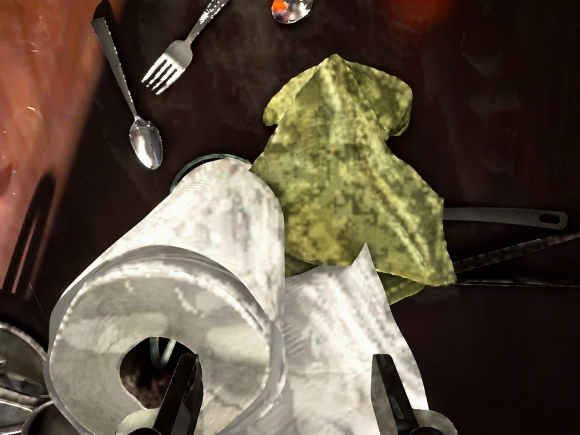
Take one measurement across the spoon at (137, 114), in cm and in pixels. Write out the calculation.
Real span ≈ 16.2 cm
Edge pixels: (104, 17), (155, 168)
Span in pixels = √((155 - 104)² + (168 - 17)²) = 159 px
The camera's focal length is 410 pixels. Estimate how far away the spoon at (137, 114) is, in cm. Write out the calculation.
Depth = focal length · real span / span in pixels = 410 · 16.2 / 159 = 41.8 cm
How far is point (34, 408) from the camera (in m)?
0.491
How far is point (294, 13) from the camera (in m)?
0.420
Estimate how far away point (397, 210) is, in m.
0.413
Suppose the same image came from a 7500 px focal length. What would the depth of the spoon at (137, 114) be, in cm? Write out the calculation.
Depth = focal length · real span / span in pixels = 7500 · 16.2 / 159 = 764.2 cm
